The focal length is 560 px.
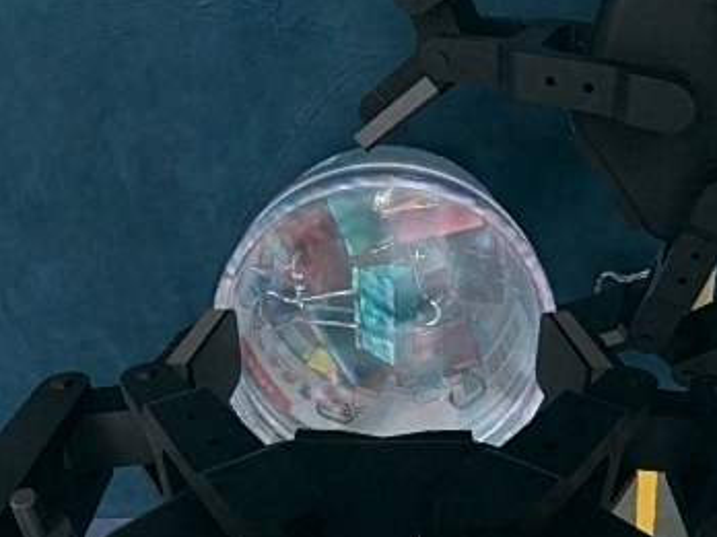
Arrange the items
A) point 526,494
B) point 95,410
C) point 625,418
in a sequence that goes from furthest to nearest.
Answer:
1. point 95,410
2. point 625,418
3. point 526,494

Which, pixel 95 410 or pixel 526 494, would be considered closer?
pixel 526 494

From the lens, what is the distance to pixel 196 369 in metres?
0.122

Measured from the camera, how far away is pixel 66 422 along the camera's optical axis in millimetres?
96

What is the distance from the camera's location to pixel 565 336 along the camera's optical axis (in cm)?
12.9

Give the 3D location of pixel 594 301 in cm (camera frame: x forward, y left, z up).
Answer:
(17.8, -7.9, -1.1)

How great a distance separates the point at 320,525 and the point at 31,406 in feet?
0.226

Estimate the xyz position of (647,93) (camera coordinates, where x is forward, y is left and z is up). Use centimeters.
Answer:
(10.4, -6.0, 3.7)

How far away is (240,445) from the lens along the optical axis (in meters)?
0.080

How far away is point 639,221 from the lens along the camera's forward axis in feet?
0.437

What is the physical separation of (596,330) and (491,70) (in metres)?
0.086

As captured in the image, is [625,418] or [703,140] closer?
[625,418]

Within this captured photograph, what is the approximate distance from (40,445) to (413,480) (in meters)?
0.065

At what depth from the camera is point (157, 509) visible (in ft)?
0.244

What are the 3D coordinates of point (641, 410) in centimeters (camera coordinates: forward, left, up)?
(9.4, -5.3, -2.7)

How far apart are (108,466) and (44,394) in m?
0.021

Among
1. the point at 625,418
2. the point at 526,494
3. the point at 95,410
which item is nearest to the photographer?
the point at 526,494

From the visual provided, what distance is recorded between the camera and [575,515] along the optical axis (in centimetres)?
7.0

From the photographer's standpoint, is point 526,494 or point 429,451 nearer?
point 526,494

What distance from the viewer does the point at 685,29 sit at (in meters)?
0.098

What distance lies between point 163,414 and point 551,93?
0.105m

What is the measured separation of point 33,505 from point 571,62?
0.435 ft

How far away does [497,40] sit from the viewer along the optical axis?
126 mm
